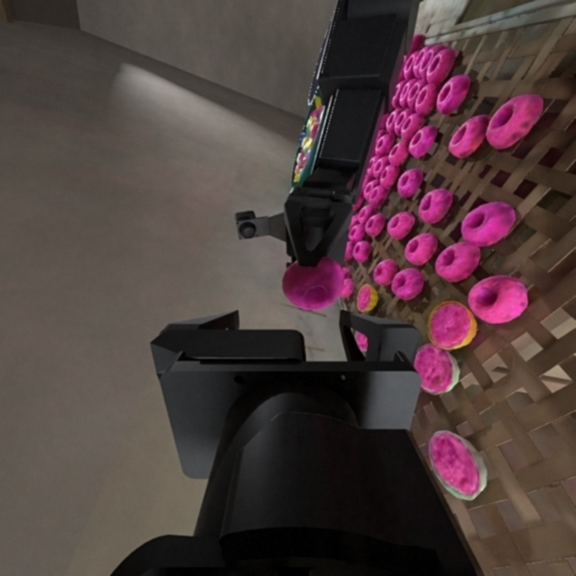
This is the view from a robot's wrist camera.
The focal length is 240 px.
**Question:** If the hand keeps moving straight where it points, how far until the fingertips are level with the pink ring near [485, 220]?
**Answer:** approximately 0.136 m

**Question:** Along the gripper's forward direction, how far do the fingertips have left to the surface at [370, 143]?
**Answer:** approximately 0.219 m

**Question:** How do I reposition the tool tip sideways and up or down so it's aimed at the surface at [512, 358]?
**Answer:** right 0.247 m, down 0.074 m

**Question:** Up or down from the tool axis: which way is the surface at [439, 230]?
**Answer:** up

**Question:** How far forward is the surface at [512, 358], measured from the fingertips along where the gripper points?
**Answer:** approximately 0.041 m

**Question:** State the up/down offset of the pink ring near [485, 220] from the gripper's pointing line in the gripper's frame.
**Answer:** up 0.063 m

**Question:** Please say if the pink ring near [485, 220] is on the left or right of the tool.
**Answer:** right

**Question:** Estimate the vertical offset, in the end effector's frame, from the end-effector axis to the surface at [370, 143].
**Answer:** up 0.161 m

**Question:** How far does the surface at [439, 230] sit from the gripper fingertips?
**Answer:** approximately 0.350 m

